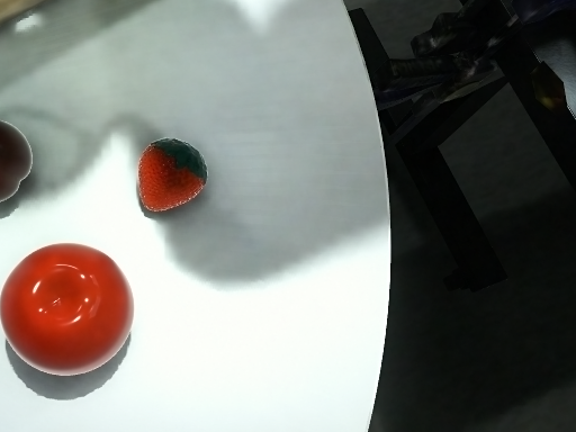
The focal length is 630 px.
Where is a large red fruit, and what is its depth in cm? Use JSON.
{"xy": [53, 322], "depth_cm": 32.2}
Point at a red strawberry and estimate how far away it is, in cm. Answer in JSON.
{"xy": [173, 171], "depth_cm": 38.7}
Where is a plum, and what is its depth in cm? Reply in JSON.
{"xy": [5, 151], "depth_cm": 37.7}
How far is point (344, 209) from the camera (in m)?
0.429
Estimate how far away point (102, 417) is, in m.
0.373
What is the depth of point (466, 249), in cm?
108.8
